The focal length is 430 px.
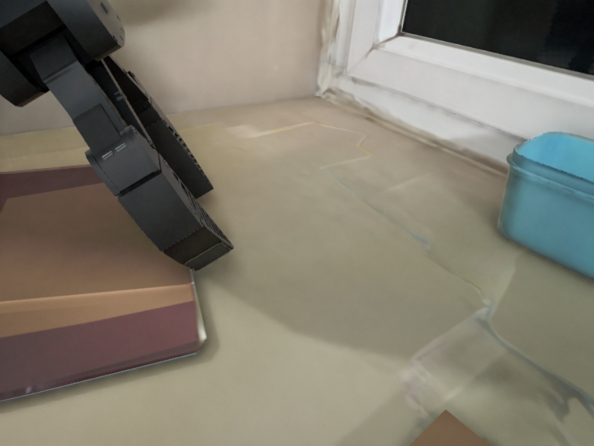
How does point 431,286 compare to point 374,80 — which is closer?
point 431,286

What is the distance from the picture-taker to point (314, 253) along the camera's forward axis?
0.29 meters

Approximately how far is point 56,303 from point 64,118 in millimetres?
284

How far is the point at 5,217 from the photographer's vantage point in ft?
0.95

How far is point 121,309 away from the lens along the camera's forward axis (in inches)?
8.97

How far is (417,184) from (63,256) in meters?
0.29

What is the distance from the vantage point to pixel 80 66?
19.0 cm

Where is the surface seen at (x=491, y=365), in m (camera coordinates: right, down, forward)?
(0.099, 0.072, 0.220)

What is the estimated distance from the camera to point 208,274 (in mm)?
264

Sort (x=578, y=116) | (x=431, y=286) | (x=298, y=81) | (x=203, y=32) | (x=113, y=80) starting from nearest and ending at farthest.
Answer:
(x=113, y=80) < (x=431, y=286) < (x=578, y=116) < (x=203, y=32) < (x=298, y=81)

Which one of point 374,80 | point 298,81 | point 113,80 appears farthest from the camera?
point 298,81

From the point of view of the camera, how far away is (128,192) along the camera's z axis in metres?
0.20

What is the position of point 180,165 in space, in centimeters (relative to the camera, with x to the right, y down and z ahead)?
(-8.4, -4.1, 31.1)

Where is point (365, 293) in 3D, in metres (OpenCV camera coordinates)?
(0.041, 0.043, 0.260)

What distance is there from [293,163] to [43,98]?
0.25 meters

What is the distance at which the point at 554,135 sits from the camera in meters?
0.35

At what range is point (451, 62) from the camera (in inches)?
17.71

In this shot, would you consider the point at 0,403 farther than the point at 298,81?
No

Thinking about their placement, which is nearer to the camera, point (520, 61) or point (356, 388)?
point (356, 388)

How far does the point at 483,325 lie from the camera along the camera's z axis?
24.5cm

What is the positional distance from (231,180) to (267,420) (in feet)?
0.75

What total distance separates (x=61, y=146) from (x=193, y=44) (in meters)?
0.18

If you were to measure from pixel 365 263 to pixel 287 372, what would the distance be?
10.3cm
